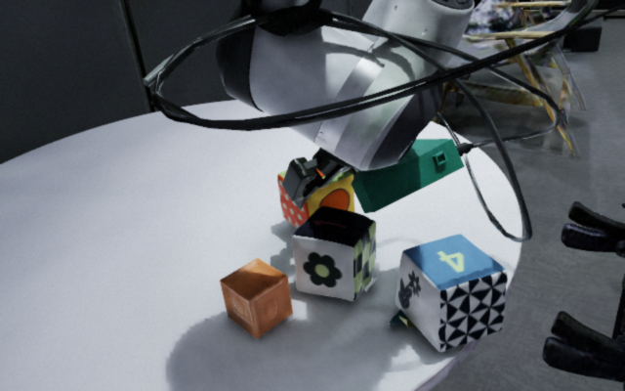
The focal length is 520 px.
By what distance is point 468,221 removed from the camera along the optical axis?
719mm

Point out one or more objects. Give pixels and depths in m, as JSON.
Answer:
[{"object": "small orange cube", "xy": [244, 289], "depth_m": 0.554}, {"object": "blue-topped patterned cube", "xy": [437, 284], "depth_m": 0.485}]

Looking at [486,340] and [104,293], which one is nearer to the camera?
[104,293]

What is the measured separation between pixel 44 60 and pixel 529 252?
162.5cm

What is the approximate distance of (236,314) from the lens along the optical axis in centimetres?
57.9

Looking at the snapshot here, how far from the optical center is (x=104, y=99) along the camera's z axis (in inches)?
53.60

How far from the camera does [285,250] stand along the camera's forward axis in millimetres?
699

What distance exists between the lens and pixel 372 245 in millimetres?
608

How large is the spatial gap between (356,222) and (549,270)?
1.402m

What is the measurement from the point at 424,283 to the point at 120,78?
1163 millimetres

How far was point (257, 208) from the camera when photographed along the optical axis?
2.640ft

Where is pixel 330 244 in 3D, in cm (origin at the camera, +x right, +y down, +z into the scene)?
(2.0, 5.4, 56.6)

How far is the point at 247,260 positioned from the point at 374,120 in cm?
35.6

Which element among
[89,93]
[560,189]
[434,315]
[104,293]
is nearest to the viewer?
[434,315]

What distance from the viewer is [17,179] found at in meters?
0.987

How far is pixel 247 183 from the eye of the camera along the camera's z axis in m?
0.883

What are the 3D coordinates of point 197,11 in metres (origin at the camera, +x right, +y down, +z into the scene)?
(-0.366, -0.587, 1.658)
